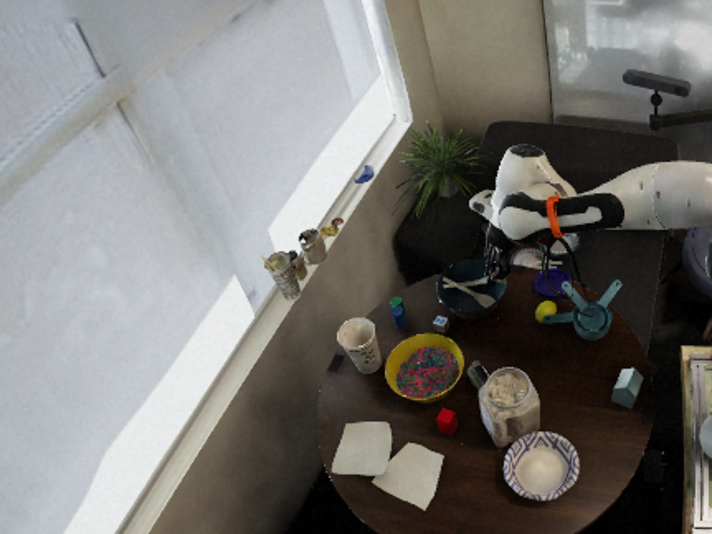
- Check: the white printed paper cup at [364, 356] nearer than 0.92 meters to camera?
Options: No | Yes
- No
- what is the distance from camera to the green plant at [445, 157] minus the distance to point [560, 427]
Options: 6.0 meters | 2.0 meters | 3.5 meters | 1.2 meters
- 1.2 meters
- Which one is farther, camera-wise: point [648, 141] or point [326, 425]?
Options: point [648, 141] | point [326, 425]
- point [648, 141]
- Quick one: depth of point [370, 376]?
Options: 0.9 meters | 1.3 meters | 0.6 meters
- 1.3 meters
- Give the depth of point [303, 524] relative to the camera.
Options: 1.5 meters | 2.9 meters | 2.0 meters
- 2.0 meters
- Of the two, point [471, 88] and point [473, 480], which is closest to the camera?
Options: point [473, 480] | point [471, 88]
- point [473, 480]
